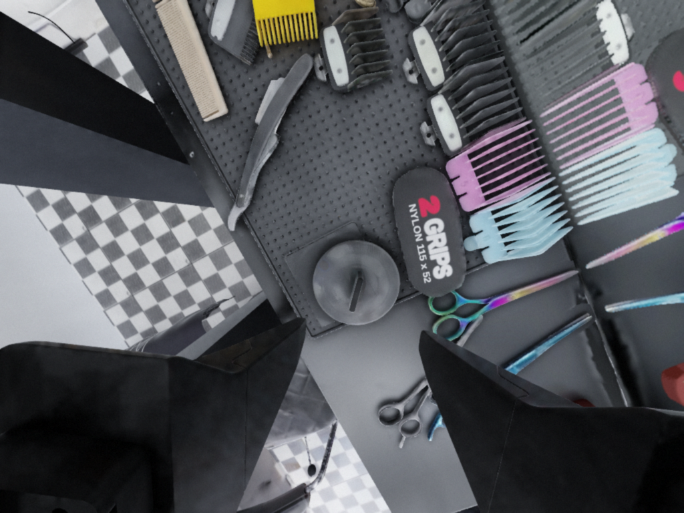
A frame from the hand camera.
3D distance between point 135,3 and the black clipper guard @ 449,117	27.9 cm.
direct distance the grey round scalp brush @ 345,292–the pink clipper guard @ 478,200	13.7 cm.
depth at the grey round scalp brush @ 345,292	18.3 cm.
closer to viewer point 209,192 vs the black clipper guard @ 449,117	The black clipper guard @ 449,117.
deeper object, point 10,89 vs the pink clipper guard @ 478,200	Point 10,89.
point 678,371 observed depth	15.8 cm.
point 467,232 / point 13,292 distance	198.2 cm.
